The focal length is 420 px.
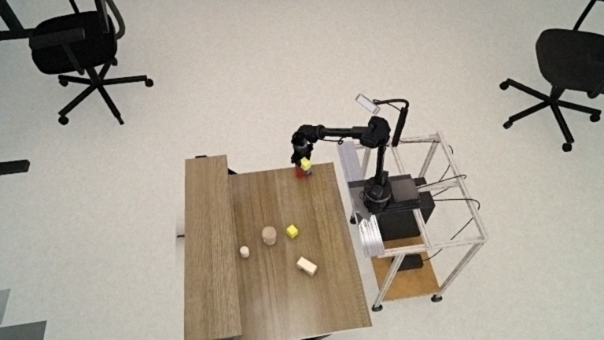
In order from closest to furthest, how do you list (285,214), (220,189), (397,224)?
(220,189), (285,214), (397,224)

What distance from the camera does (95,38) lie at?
2.467 metres

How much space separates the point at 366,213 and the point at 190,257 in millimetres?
630

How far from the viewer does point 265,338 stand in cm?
128.2

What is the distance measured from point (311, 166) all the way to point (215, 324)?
2.174ft

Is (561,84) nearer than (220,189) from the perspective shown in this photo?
No

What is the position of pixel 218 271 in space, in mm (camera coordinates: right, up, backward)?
(-253, -307, -1267)

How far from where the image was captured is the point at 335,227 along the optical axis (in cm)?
150.1

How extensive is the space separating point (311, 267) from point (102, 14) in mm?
1759

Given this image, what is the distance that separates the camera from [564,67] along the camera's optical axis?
234.7 cm

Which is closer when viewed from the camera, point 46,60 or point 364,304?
point 364,304

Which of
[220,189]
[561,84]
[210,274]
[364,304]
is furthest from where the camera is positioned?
[561,84]

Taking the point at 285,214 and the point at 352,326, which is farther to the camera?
the point at 285,214

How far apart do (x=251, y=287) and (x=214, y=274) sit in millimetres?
163

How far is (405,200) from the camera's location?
149.0cm

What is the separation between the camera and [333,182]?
1609mm

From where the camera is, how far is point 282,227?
4.914 ft

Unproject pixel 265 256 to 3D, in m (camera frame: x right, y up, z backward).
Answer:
(-0.125, -0.294, -1.436)

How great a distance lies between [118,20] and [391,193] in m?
1.962

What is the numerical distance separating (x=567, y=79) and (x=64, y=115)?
2982mm

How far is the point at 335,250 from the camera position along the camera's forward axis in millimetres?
1449

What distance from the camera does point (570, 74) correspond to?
91.10 inches

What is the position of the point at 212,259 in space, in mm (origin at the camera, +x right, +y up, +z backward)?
(-274, -274, -1290)
